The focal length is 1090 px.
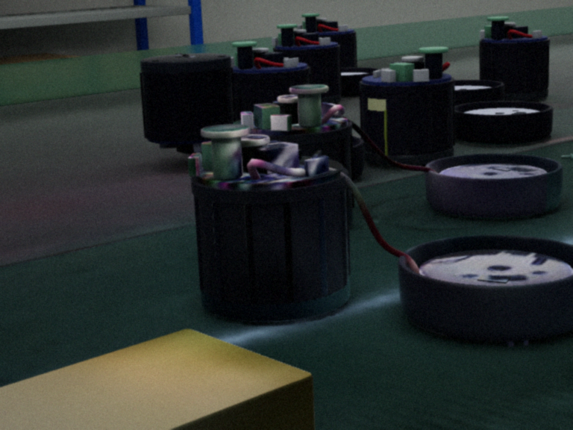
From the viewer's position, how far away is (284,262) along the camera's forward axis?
377mm

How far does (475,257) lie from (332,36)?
682mm

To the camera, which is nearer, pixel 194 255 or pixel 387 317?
pixel 387 317

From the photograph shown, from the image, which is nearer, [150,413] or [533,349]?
[150,413]

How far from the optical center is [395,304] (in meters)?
0.399

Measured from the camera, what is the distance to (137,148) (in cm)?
75.7

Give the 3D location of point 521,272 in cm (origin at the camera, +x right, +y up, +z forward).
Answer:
(8.1, -2.0, 37.5)

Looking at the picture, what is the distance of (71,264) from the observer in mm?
471

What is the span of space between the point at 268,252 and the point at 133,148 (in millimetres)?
399

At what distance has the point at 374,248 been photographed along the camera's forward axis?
475 millimetres

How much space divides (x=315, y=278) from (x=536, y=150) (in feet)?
1.116

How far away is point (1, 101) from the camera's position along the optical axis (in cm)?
105.0

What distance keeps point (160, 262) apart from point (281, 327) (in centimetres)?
10.5

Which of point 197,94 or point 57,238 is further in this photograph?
point 197,94

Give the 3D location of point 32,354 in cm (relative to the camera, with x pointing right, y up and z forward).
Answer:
(-8.4, -4.7, 36.4)

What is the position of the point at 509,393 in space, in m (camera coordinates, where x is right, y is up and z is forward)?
(0.064, -0.051, 0.315)

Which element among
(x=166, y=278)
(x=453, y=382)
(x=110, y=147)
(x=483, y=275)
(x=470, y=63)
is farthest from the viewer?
(x=470, y=63)

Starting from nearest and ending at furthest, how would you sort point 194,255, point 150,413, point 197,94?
point 150,413 → point 194,255 → point 197,94

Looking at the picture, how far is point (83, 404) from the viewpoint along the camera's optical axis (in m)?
0.264

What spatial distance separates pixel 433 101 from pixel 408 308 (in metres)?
0.287

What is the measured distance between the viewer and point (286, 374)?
0.911 feet

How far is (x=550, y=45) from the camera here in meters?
1.376

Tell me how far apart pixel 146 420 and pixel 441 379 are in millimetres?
108
